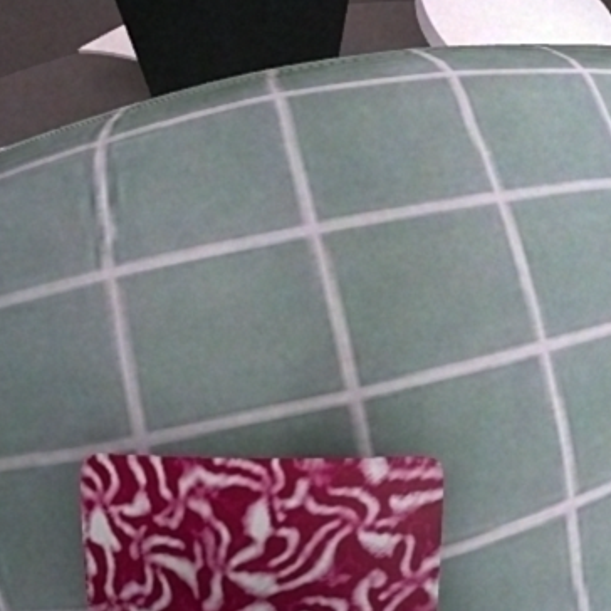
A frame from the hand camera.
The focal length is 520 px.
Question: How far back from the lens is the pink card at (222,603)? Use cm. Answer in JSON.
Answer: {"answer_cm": 7.0}

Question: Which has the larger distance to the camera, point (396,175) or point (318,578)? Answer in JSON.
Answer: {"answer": "point (396,175)"}

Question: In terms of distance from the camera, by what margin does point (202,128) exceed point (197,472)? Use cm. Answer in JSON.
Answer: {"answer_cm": 4.7}

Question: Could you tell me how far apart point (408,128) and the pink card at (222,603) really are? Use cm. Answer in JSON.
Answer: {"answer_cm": 11.1}

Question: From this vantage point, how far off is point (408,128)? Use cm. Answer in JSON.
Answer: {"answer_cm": 12.3}

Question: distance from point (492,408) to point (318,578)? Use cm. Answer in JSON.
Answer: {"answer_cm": 5.9}

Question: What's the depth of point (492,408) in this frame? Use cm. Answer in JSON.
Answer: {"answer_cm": 11.0}

